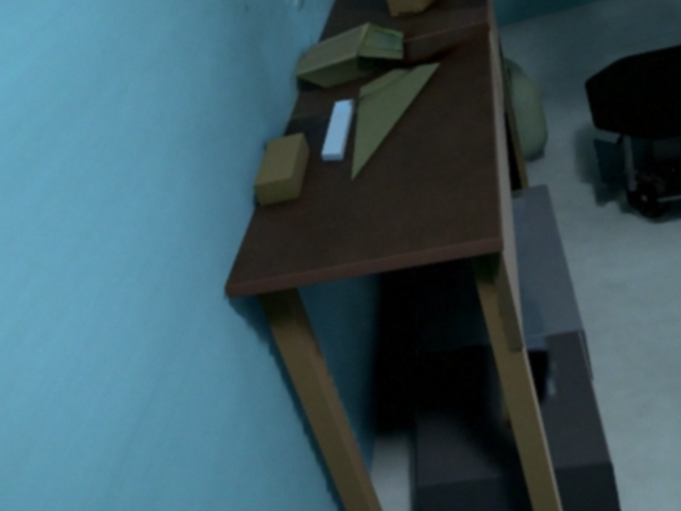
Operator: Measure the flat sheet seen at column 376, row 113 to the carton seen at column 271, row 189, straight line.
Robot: 0.31 meters
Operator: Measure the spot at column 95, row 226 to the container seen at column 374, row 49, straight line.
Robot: 0.98 meters
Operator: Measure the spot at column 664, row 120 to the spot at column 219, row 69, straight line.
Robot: 1.28 meters
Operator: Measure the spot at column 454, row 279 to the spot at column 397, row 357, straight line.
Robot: 0.25 meters
